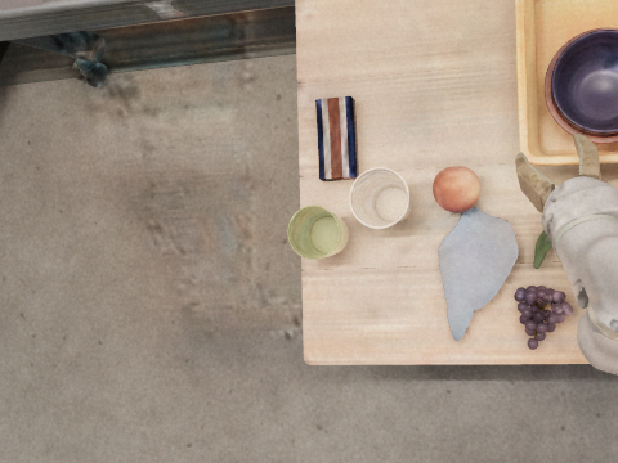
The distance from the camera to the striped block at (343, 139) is 1.28 m.
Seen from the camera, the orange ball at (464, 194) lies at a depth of 1.19 m.
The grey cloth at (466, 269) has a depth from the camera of 1.24 m.
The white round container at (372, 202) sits 1.27 m from the camera.
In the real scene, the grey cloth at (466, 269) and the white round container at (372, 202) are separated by 0.17 m, point to point.
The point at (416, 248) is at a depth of 1.27 m.
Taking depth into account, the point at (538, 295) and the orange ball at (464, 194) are 0.18 m apart.
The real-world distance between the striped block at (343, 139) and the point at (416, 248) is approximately 0.20 m.
